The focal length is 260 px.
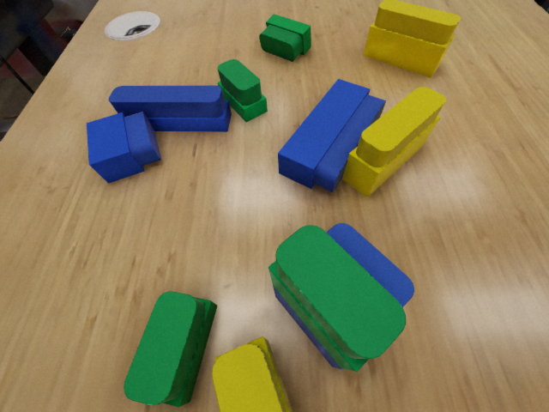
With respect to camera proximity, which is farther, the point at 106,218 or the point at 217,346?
the point at 106,218

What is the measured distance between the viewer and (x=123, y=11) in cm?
47.3

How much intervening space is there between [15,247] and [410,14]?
481 millimetres

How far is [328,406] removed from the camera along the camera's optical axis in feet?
0.556

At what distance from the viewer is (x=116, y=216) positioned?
0.252m

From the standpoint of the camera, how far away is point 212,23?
0.433m

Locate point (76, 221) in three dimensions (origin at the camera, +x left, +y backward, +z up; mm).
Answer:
(192, -251, -15)

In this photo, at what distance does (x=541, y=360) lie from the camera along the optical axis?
176 mm

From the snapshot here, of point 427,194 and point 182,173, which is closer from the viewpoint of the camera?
point 427,194

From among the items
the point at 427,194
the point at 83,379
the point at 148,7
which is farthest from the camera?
the point at 148,7

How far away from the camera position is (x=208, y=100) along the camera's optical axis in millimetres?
270

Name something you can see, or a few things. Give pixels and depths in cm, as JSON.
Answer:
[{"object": "grommet cap", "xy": [150, 20], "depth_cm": 44.5}, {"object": "blue block", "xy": [327, 128], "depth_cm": 25.3}, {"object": "yellow block", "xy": [420, 32], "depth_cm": 30.5}, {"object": "green block", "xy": [284, 44], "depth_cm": 34.9}]

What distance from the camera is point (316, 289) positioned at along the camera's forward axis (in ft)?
0.369

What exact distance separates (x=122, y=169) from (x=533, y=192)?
1.306 feet

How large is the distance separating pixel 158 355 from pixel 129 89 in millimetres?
271

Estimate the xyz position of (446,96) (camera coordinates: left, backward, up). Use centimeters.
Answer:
(-20.8, -31.3, 13.2)

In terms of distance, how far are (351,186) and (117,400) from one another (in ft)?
0.822

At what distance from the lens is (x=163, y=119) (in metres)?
0.292
